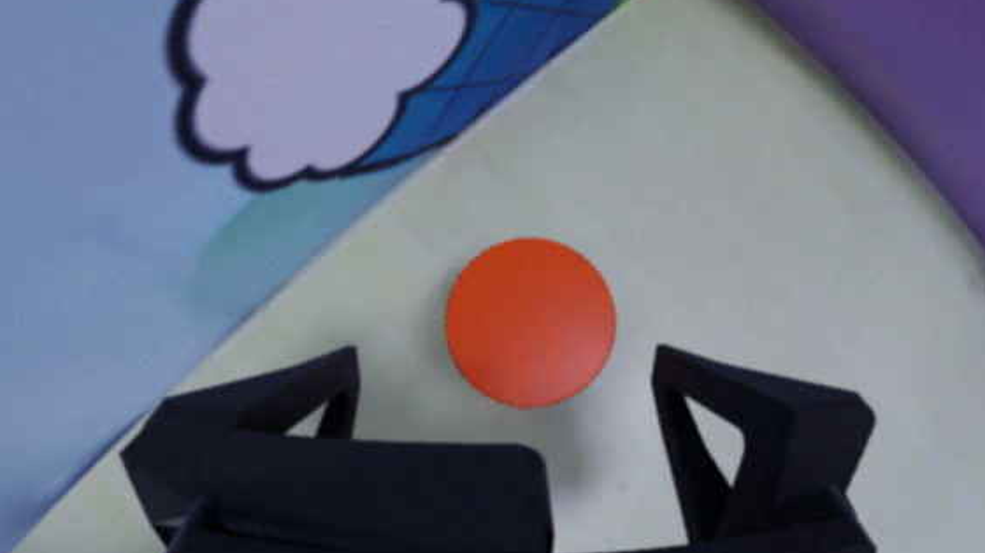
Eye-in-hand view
* **Up or down in image to aim the gripper at the orange cylinder:** up
* **forward end effector travel left to the orange cylinder:** 0.9 centimeters
* **fingertips → the point at (529, 322):** 1.5 centimeters
* **fingers-to-point at (518, 309) vertical offset, tool frame:** up by 1.5 centimeters
